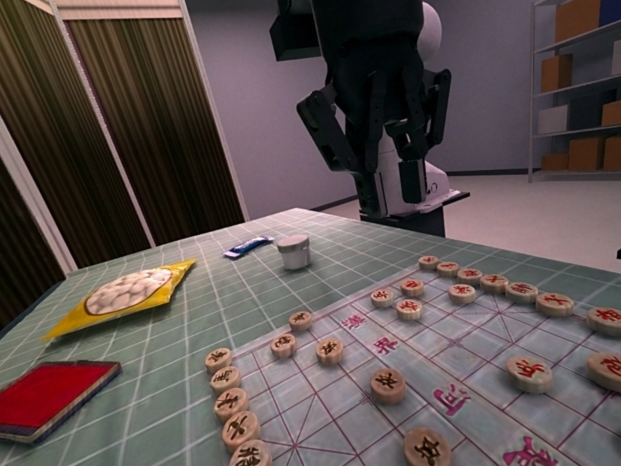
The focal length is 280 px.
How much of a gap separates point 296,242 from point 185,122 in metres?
1.19

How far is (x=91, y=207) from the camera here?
1.05 m

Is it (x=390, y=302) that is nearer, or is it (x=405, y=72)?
(x=405, y=72)

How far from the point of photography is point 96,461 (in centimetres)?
20.4

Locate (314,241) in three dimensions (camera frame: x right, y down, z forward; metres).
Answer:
(0.009, 0.019, 0.597)

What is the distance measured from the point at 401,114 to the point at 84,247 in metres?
1.14

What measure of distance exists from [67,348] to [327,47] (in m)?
0.49

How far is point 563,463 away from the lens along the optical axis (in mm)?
140

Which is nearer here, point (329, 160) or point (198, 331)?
point (329, 160)

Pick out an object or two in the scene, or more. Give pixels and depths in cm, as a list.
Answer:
- xiangqi cannon [601,365]: 17.4 cm
- xiangqi soldier [525,371]: 18.2 cm
- xiangqi advisor [236,430]: 18.8 cm

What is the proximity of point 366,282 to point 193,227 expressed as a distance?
1.26 metres

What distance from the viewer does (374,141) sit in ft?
0.70

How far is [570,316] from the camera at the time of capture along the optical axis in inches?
9.23

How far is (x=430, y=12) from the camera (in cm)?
49.7

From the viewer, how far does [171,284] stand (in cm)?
46.3

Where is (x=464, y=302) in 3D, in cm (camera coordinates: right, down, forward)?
(15.4, 7.0, 27.8)

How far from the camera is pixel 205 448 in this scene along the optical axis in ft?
0.64

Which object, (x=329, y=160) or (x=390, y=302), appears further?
(x=390, y=302)
